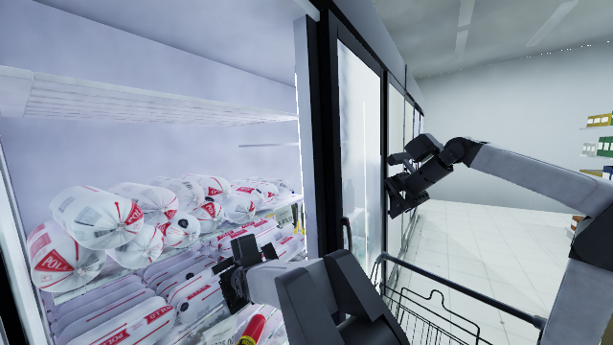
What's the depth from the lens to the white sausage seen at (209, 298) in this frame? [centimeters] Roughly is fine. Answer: 54
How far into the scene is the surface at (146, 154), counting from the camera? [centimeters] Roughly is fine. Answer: 77
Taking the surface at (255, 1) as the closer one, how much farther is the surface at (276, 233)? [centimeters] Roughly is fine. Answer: 19
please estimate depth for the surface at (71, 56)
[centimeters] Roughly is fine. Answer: 60
